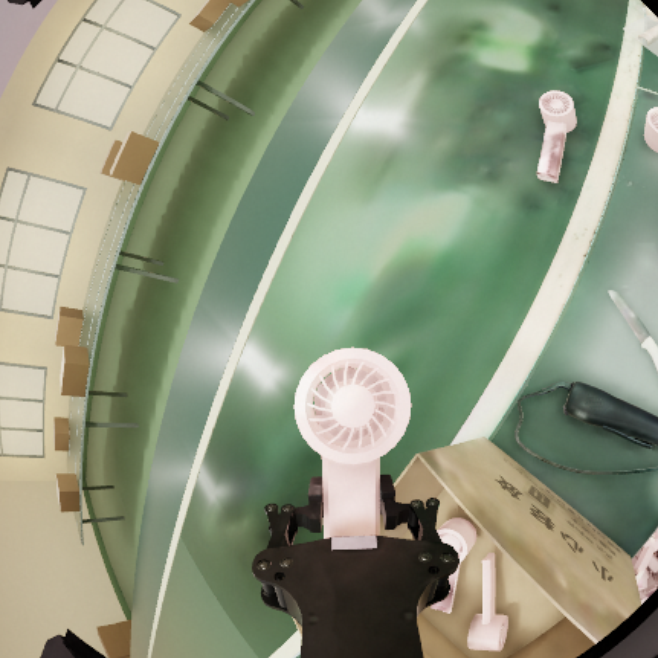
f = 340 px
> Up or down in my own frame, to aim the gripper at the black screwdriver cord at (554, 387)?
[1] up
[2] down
2
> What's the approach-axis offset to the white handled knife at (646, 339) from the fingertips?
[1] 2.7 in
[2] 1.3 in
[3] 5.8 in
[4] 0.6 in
3
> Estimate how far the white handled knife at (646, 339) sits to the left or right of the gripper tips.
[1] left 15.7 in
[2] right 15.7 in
2
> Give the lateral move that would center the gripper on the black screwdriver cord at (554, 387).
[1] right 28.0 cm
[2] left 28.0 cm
1
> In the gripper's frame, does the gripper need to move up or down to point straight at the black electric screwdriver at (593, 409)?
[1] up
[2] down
2
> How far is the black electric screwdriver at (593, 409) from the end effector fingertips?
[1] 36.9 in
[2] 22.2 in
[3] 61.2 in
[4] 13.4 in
4
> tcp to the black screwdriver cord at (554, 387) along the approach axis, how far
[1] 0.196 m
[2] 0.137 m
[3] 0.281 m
1
